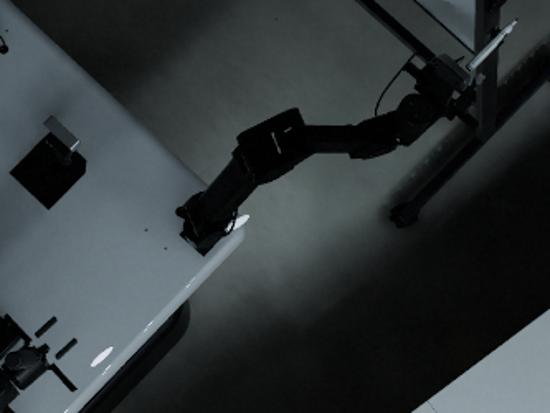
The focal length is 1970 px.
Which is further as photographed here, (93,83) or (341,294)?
(341,294)

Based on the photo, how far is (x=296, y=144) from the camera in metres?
3.272

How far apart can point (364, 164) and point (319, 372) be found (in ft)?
1.561

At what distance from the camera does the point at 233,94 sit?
4445mm

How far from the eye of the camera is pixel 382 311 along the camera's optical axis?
4.306m

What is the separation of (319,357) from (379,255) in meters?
0.261

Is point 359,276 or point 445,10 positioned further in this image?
point 359,276

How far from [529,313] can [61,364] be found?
3.817 ft

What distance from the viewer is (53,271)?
364.1 cm

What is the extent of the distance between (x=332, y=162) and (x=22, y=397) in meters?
1.088

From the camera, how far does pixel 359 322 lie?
430.5cm

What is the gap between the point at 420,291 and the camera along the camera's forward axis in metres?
4.309

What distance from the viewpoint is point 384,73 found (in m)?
4.427

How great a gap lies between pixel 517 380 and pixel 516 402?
0.038 meters

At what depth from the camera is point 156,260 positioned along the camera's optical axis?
3626 mm

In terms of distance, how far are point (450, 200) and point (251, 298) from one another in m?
0.488

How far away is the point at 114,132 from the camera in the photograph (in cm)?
369.7

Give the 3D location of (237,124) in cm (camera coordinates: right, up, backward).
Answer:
(-8.5, 18.4, -442.9)

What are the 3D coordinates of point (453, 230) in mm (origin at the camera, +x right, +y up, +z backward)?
(393, -53, -4333)

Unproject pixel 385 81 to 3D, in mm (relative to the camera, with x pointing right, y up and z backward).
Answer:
(249, 281, -4422)

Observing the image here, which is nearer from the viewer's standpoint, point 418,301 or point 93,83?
point 93,83
